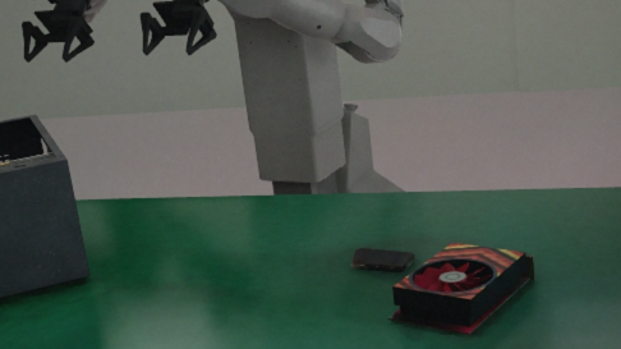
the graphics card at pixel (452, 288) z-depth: 1.2 m
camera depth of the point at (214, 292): 1.4 m
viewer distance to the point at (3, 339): 1.3 m
